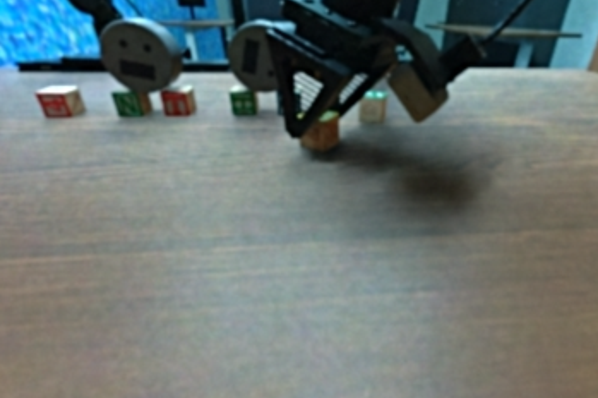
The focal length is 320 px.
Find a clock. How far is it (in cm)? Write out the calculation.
Position in the image: (144, 69)
Opposite edges: (141, 19), (141, 92)
Size in the image = 92 - 19 = 73 px
True size ≈ 7.6 cm
Distance = focal length * true size / size in the image = 320 * 7.6 / 73 = 33.3 cm
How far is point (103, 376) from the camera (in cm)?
11.5
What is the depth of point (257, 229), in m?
0.195
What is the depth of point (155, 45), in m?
0.349
